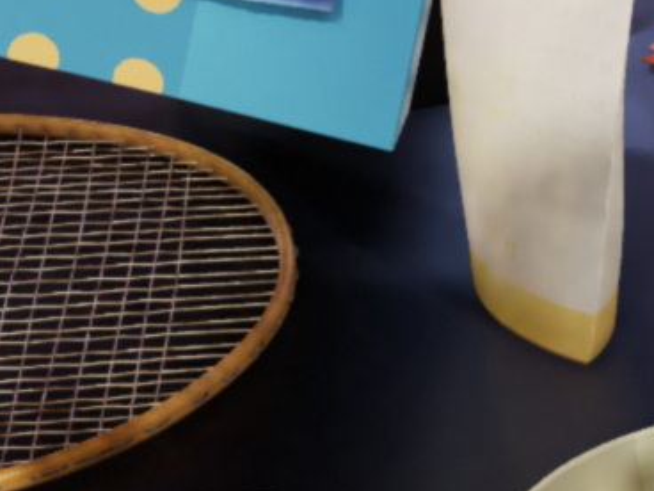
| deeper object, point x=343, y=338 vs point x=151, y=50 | point x=343, y=338 |
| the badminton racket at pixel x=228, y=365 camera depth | 1115mm |
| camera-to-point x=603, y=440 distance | 1073mm |
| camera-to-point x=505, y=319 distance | 1141mm |
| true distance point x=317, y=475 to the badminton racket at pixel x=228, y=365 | 66mm |
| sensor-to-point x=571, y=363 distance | 1119mm |
